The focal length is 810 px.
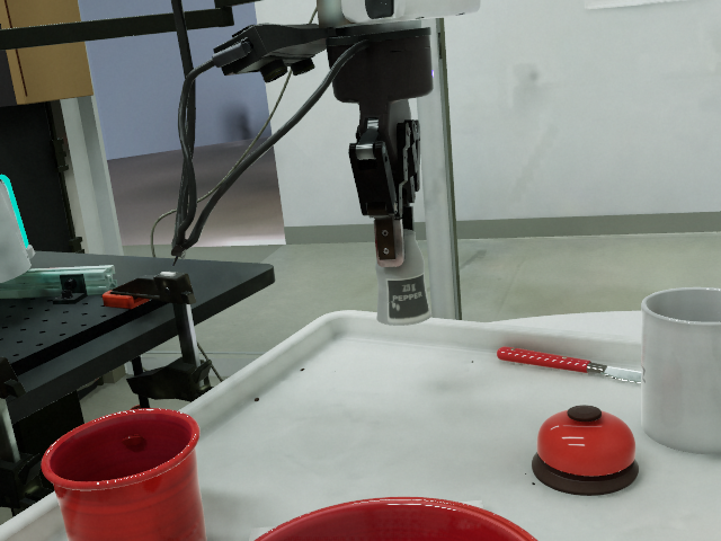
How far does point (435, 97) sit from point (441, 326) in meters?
1.546

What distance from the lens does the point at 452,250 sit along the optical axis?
2355 millimetres

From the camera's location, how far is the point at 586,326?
82.7cm

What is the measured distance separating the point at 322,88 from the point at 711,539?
0.360 m

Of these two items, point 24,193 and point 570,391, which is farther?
point 24,193

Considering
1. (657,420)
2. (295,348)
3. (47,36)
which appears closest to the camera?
(657,420)

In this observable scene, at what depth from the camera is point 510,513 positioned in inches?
20.18

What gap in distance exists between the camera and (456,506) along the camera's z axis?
1.375 feet

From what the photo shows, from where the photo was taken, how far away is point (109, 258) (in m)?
1.036

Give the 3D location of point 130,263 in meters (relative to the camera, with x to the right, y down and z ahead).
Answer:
(-0.287, -0.009, 1.003)

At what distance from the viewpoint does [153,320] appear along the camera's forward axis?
2.537 feet

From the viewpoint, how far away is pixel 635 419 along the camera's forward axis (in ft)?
2.019

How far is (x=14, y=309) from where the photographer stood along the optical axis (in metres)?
0.812

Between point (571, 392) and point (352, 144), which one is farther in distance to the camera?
point (571, 392)

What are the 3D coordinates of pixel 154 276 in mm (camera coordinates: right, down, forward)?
(-190, 6, 746)

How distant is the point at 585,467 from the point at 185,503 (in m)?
0.252

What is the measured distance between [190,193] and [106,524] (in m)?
0.216

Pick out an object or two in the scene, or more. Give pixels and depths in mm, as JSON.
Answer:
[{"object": "grey pepper shaker", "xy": [407, 301], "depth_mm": 632}, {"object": "red-handled knife", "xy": [585, 364], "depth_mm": 701}]
